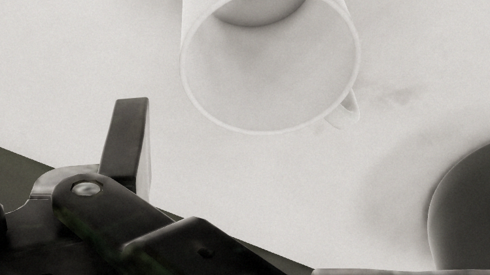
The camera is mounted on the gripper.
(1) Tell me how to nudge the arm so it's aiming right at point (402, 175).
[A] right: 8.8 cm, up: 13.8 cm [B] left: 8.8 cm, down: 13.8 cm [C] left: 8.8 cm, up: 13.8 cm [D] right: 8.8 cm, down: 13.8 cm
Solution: [D]
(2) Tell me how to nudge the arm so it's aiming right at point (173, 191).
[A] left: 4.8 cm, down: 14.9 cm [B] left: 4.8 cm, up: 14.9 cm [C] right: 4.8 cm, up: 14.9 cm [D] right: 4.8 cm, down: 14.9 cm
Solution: [A]
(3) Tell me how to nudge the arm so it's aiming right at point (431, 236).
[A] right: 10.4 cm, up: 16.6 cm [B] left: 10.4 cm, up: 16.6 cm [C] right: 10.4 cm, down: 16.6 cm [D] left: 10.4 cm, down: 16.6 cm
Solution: [C]
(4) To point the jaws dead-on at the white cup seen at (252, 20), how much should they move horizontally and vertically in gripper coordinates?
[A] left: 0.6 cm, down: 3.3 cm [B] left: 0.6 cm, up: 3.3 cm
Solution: [A]
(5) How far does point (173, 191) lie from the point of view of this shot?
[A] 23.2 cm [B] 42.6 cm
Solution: [B]
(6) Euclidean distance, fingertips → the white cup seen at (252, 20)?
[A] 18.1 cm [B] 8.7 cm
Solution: [A]
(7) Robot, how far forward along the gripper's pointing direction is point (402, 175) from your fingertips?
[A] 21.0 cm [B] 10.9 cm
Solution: [A]
